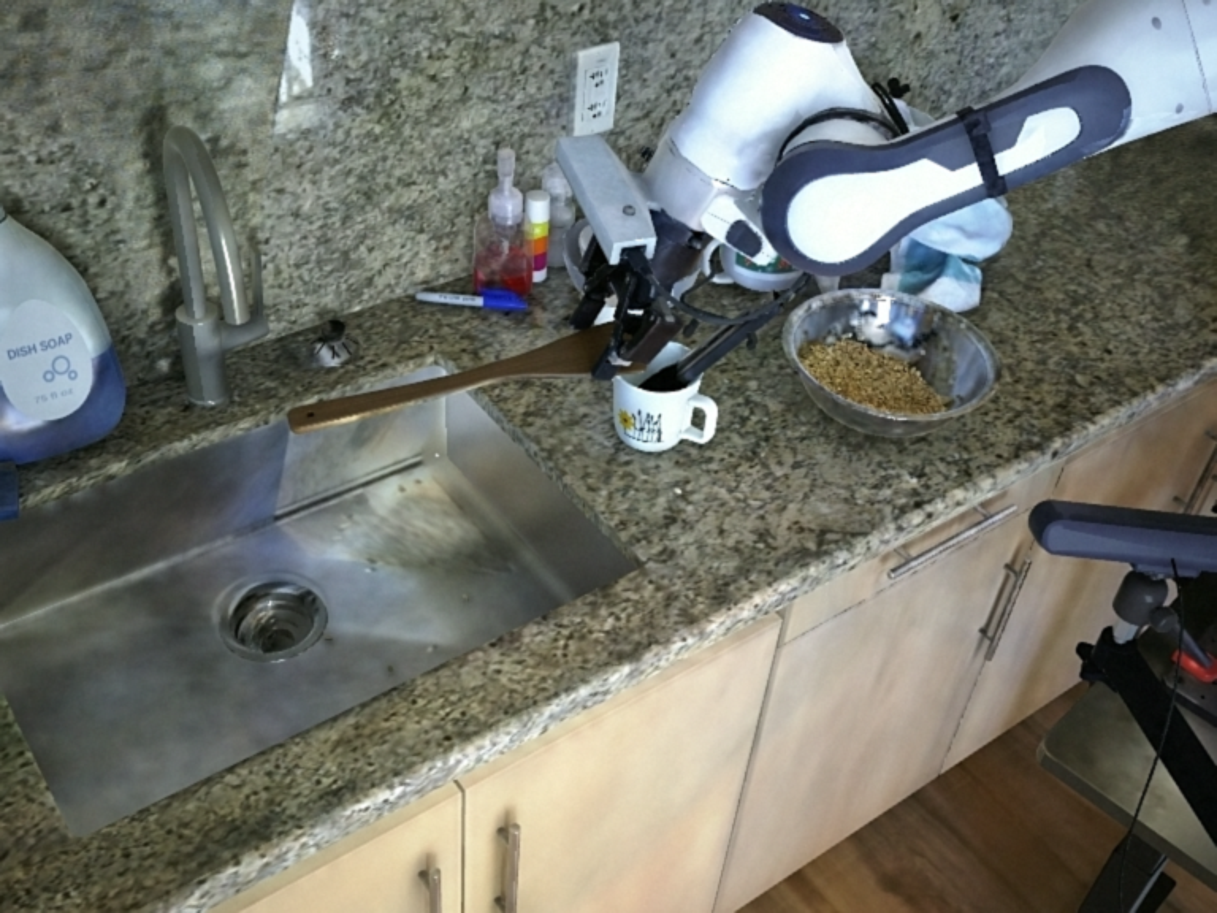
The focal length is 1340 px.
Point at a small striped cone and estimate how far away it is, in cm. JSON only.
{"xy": [346, 347], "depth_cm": 150.2}
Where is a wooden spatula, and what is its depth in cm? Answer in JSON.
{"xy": [561, 363], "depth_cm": 119.1}
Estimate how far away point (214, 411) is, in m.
1.423
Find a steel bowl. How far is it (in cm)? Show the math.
Location: (881, 319)
Endpoints: (781, 337), (994, 390)
Size in the image = √((994 - 781)² + (390 - 337)²) = 219 px
Actual size ≈ 23.6 cm
Depth = focal length · actual size / size in the image = 1340 · 23.6 / 219 = 144.4 cm
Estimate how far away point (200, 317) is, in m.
1.367
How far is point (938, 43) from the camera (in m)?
1.942
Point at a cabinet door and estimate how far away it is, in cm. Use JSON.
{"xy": [820, 780], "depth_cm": 173.9}
